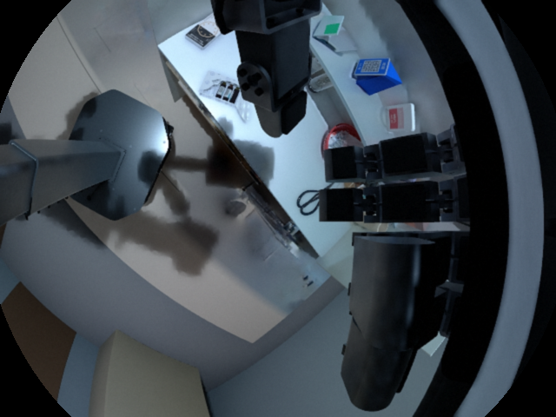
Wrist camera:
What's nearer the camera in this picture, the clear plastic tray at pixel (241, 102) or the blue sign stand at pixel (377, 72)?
blue sign stand
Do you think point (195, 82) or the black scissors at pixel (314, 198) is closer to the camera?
point (195, 82)
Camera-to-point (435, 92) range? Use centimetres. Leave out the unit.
34.4
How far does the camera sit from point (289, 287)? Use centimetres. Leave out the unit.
193.2
